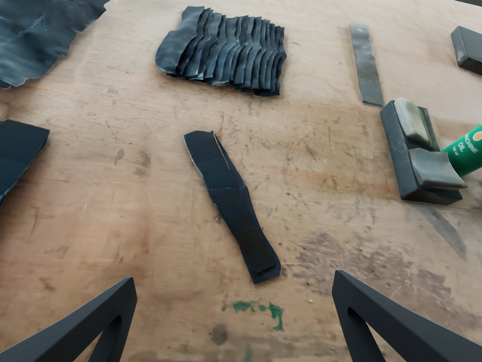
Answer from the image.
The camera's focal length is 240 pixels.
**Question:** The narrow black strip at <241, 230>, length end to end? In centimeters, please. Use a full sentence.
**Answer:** The actual length of the narrow black strip at <241, 230> is close to 19.8 centimeters.

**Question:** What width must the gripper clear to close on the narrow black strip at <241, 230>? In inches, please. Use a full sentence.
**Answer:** The physical width of the narrow black strip at <241, 230> comes out to 1.3 inches.

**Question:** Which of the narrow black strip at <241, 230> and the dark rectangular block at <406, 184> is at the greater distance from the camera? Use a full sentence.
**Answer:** Checking the narrow black strip at <241, 230> against the dark rectangular block at <406, 184>, the farther from the camera turns out to be the dark rectangular block.

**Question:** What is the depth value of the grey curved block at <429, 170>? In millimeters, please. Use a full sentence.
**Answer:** In this image, the depth of the grey curved block at <429, 170> is roughly 325 millimeters.

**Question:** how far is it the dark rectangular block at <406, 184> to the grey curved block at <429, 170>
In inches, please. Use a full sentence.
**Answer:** Measured point to point, the dark rectangular block at <406, 184> and the grey curved block at <429, 170> are 1.2 inches apart.

